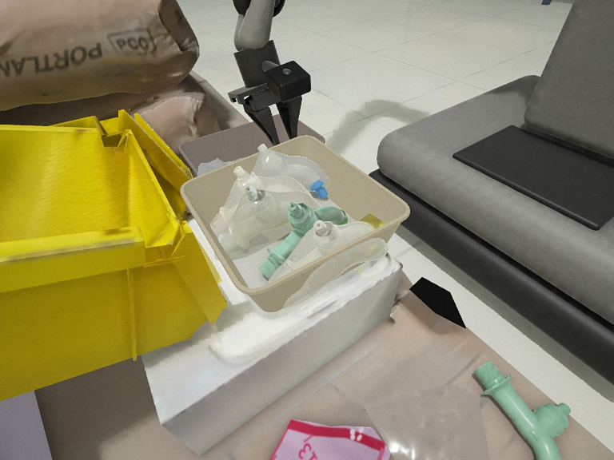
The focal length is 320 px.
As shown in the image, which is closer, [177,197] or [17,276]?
[17,276]

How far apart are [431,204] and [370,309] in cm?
25.9

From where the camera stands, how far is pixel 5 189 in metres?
0.26

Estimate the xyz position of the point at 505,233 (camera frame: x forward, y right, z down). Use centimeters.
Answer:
(42.2, 26.0, 0.5)

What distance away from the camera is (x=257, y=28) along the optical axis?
0.40 meters

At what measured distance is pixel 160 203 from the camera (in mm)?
339

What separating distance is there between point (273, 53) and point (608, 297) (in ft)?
1.60

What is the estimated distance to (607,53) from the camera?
1.276 feet

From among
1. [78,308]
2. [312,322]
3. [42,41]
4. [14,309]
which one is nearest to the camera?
[14,309]

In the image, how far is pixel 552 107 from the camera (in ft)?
1.51

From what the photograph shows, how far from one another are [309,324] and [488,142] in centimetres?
41.6

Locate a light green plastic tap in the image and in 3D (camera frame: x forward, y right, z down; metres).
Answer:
[551, 426], at (0.284, 0.215, 0.173)

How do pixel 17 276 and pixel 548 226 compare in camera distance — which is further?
pixel 548 226

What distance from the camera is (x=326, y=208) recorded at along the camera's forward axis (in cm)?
31.7

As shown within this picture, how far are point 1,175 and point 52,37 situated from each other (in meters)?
0.21

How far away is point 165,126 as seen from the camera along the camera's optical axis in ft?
1.57

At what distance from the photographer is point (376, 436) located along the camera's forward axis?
0.30 m

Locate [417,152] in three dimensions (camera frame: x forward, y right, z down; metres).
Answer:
(0.512, 0.176, -0.123)
